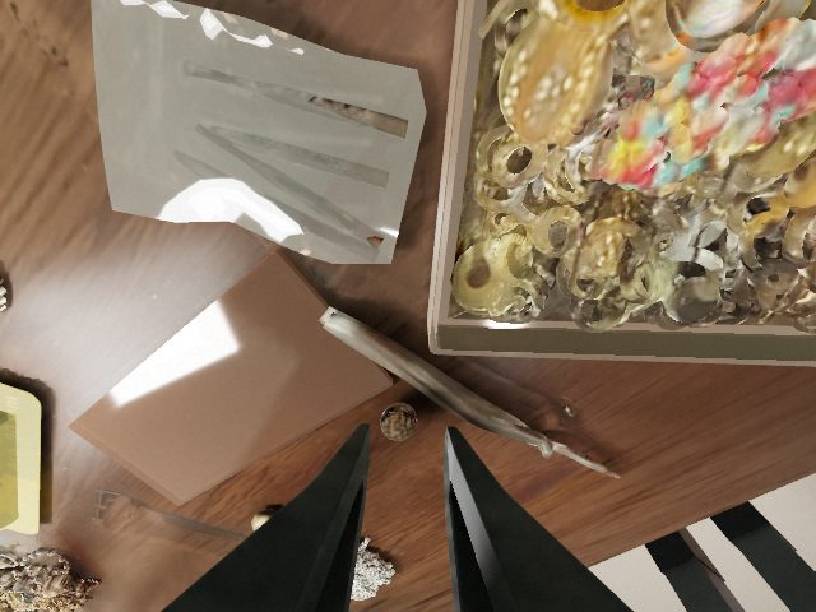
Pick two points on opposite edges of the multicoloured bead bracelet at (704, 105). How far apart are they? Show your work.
Real size ≈ 1.8 cm
Endpoints: (681, 66), (736, 157)
Size in the image = √((736 − 681)² + (157 − 66)²) = 106 px
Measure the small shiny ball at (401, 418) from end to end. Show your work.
Real size ≈ 1.2 cm
Endpoints: (385, 435), (412, 408)
Size in the image = √((412 − 385)² + (435 − 408)²) = 38 px
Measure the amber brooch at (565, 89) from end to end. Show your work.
Real size ≈ 2.1 cm
Endpoints: (501, 66), (602, 103)
Size in the image = √((602 − 501)² + (103 − 66)²) = 108 px
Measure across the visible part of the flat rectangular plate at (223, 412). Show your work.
Real size ≈ 5.3 cm
Endpoints: (174, 336), (272, 452)
Size in the image = √((272 − 174)² + (452 − 336)²) = 152 px
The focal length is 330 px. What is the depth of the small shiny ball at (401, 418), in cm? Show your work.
Distance from the camera = focal length × real size / size in the image = 330 × 1.2 / 38 = 10.4 cm
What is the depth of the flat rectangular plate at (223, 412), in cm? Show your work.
Distance from the camera = focal length × real size / size in the image = 330 × 5.3 / 152 = 11.5 cm
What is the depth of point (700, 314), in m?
0.078
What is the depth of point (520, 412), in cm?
11.5
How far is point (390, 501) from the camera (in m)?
0.135
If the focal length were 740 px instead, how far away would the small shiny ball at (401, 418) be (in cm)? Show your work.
Distance from the camera = focal length × real size / size in the image = 740 × 1.2 / 38 = 23.4 cm
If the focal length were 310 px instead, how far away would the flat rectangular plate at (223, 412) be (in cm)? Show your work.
Distance from the camera = focal length × real size / size in the image = 310 × 5.3 / 152 = 10.8 cm
